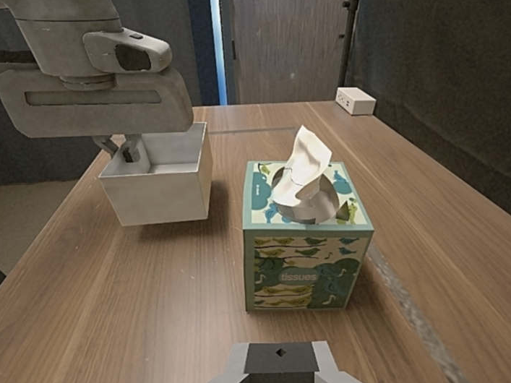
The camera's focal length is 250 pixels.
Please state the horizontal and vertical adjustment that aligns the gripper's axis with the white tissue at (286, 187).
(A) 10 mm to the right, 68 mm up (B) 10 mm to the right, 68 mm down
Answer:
A
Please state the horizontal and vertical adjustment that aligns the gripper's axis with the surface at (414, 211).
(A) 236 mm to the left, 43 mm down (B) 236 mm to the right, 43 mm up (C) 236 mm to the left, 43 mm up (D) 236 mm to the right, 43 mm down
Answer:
B
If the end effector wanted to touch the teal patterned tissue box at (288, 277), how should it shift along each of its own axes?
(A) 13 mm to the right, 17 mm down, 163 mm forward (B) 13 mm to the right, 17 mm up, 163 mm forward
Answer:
A
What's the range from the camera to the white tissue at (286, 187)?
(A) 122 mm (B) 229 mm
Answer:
B
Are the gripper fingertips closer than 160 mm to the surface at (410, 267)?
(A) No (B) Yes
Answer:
A
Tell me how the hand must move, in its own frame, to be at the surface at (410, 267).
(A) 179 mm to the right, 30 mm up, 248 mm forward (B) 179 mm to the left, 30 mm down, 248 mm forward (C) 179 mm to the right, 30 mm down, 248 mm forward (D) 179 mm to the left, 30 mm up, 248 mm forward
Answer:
C
